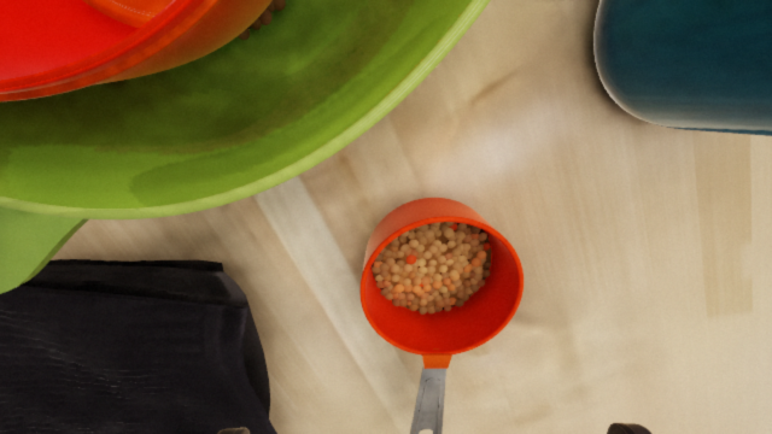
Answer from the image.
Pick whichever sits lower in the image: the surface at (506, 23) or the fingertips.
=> the fingertips
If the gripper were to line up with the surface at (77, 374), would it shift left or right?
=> left
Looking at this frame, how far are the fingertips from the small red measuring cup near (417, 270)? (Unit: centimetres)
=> about 8.1 cm
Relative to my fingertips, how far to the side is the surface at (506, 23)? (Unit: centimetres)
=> right: 4.1 cm
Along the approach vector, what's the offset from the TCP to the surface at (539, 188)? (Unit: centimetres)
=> about 8.9 cm
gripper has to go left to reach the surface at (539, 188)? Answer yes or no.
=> no
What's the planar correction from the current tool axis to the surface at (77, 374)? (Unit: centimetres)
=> left: 16.4 cm, down: 4.7 cm
